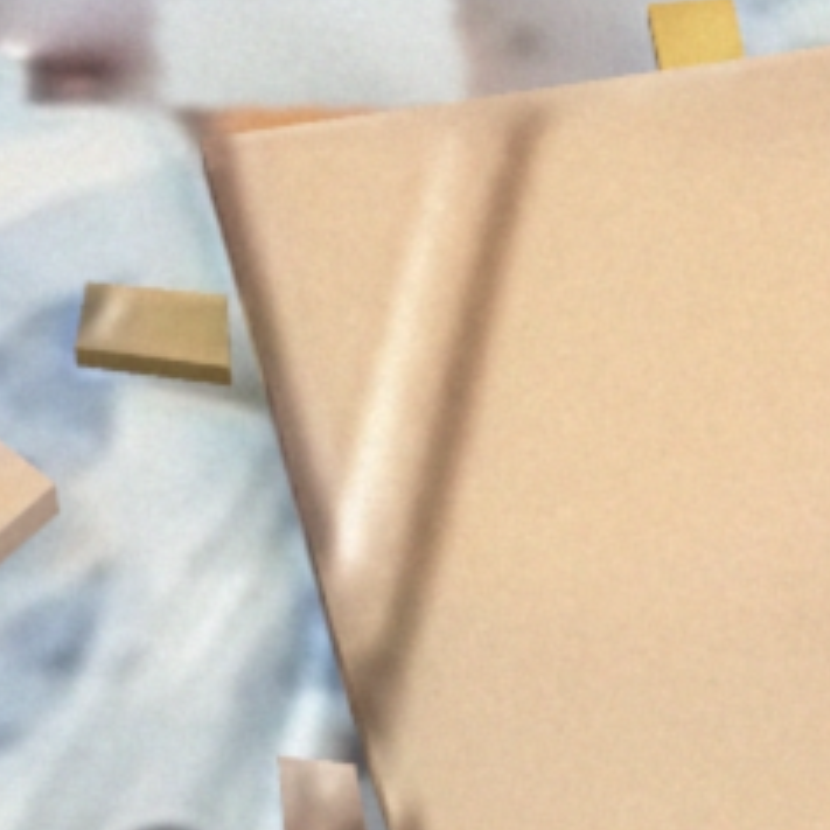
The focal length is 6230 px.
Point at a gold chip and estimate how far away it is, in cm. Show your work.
Position in the image: (110, 320)
Opposite edges: (80, 322), (231, 341)
Size in the image = sqrt((231 - 80)^2 + (341 - 322)^2) = 152 px
Physical size ≈ 1.5 cm
Distance = focal length * physical size / size in the image = 6230 * 1.5 / 152 = 61.5 cm
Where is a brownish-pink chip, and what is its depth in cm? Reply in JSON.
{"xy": [309, 824], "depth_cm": 56.2}
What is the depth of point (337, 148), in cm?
61.9
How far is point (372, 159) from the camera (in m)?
0.618
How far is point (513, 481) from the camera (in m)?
0.588
